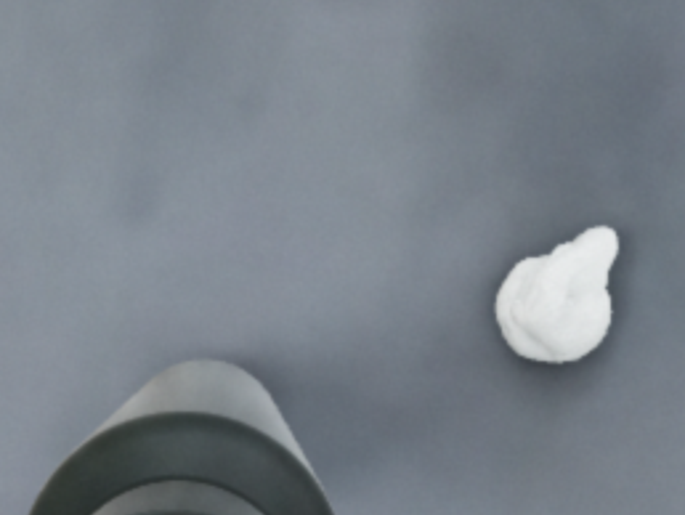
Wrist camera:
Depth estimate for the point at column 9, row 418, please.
38.1 cm

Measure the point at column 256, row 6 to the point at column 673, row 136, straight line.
20.5 cm

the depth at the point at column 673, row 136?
43.4 cm

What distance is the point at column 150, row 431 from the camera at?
17.4 cm

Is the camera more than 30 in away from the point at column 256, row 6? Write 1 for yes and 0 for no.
0

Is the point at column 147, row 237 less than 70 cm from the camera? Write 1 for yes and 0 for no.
1

